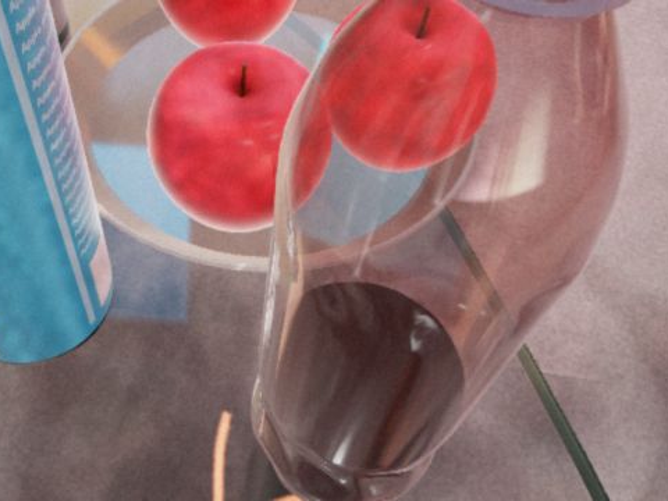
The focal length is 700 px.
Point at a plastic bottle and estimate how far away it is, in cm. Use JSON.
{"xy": [497, 145], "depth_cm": 10.2}
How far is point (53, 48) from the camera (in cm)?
19.1
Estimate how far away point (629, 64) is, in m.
0.98
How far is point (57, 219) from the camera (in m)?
0.22
